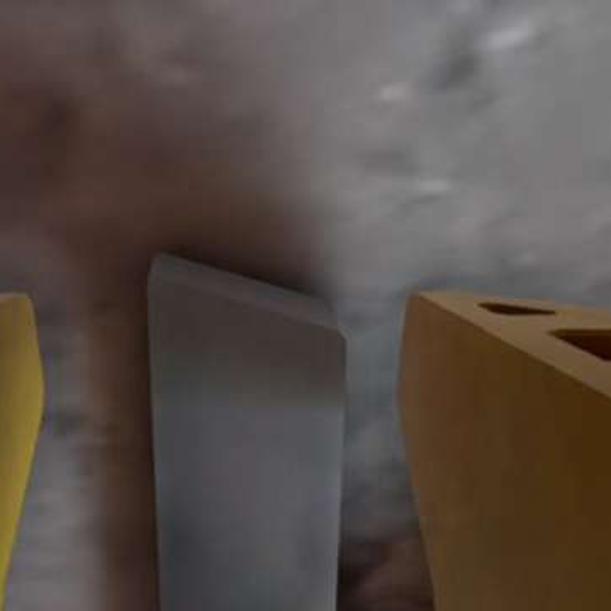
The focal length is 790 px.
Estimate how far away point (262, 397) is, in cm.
8.5
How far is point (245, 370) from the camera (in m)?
0.083
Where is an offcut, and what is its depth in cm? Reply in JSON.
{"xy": [236, 515], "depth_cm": 9.1}
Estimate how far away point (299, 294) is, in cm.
8.8
